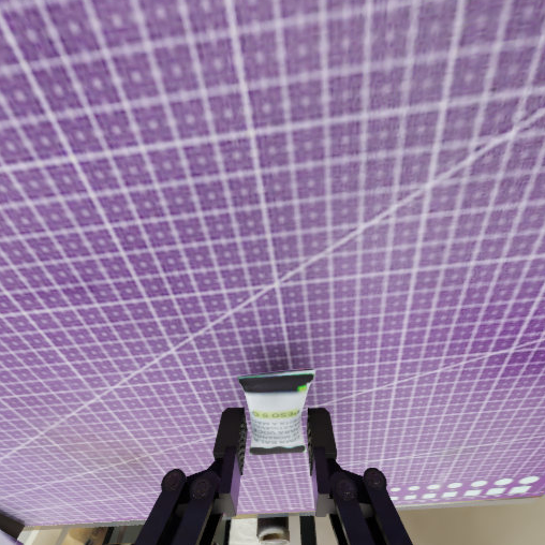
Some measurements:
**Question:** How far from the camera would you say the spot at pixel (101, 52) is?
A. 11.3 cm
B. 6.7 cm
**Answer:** B

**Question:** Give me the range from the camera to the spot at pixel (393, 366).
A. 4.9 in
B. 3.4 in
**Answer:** A

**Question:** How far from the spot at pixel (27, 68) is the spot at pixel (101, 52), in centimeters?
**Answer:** 1.9 cm

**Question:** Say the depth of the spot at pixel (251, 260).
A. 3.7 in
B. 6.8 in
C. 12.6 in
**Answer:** A

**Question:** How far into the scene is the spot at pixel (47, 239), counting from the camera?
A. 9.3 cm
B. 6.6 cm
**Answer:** A

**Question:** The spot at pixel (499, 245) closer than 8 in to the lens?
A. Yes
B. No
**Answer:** A

